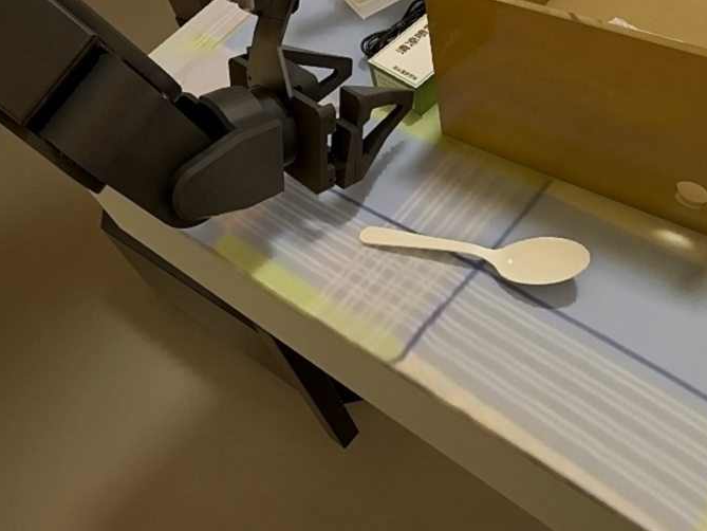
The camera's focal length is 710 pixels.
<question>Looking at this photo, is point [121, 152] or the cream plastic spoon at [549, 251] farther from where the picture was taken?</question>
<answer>cream plastic spoon at [549, 251]</answer>
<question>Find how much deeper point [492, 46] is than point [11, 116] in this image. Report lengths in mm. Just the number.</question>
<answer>76</answer>
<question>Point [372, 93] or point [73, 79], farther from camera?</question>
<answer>point [372, 93]</answer>
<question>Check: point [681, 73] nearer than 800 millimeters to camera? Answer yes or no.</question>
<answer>Yes</answer>
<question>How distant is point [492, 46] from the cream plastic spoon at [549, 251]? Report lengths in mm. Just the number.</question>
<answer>131</answer>
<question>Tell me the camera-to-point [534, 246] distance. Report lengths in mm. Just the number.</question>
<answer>456</answer>
